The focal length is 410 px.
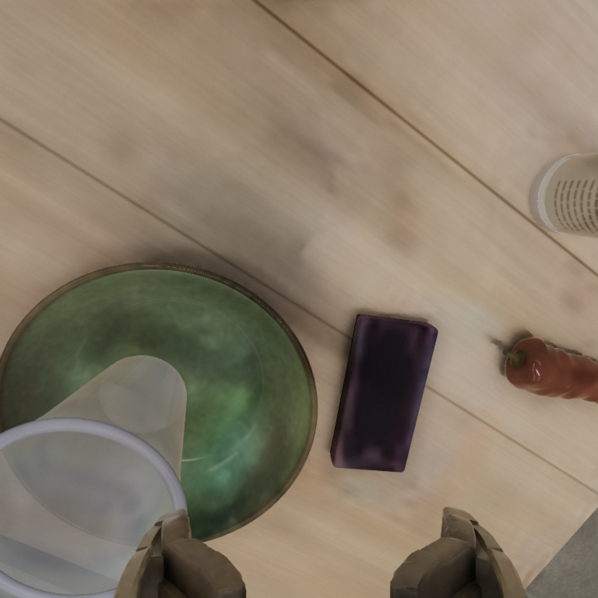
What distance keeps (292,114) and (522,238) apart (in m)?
0.20

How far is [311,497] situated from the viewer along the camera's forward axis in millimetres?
365

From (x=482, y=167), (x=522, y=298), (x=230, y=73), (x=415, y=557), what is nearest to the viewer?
(x=415, y=557)

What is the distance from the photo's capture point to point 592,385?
1.093 feet

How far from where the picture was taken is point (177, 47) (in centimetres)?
27.0

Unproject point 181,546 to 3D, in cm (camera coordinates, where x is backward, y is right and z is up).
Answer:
(-13.1, -3.8, -7.9)

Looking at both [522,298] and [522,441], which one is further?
[522,441]

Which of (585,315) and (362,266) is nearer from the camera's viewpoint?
(362,266)

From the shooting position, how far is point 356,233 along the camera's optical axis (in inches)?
12.27

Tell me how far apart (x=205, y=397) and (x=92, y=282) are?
124 millimetres

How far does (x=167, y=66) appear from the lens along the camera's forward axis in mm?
272

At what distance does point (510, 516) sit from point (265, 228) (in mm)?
358

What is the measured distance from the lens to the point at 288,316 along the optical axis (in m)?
0.32

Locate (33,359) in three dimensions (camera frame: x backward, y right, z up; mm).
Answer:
(-266, -172, -39)

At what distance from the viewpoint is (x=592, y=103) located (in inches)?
12.06

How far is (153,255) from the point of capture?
300 millimetres

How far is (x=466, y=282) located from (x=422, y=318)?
4.5 cm

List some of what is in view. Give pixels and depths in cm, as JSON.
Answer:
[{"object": "dark purple rectangular block", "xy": [388, 380], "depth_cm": 32.1}, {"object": "reddish-brown pepper", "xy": [559, 376], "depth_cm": 32.0}]
